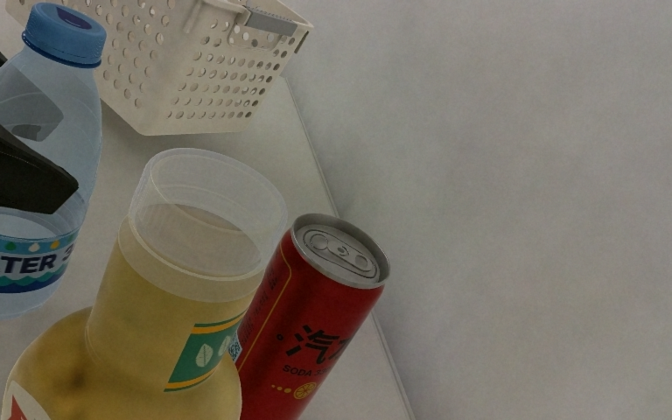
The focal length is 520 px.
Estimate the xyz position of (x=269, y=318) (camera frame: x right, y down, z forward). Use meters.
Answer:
(-0.031, 0.052, 0.247)

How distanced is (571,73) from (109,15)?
1.782ft

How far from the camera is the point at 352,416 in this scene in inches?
14.54

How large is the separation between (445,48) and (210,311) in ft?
1.38

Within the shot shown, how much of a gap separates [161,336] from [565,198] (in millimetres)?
266

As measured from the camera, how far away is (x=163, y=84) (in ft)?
1.46

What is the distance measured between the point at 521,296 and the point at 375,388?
0.14 metres

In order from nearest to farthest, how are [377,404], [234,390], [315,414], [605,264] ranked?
[234,390] < [605,264] < [315,414] < [377,404]

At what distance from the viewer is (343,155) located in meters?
0.64

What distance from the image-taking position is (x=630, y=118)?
0.29m

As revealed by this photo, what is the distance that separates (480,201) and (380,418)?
176 millimetres

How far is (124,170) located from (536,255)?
1.211 feet

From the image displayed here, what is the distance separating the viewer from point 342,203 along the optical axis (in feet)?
1.98

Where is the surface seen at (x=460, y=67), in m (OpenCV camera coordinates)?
(0.110, -0.126, 0.460)

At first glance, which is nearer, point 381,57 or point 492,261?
point 492,261

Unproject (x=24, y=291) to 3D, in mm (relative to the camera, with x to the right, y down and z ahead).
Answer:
(-162, 43, 270)

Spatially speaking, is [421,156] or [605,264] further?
[421,156]

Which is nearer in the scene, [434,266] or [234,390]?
[234,390]

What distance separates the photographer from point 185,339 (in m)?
0.14

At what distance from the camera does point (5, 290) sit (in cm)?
26.3

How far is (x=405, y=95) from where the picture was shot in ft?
1.76

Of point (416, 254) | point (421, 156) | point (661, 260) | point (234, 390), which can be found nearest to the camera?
point (234, 390)

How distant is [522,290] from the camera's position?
331 mm
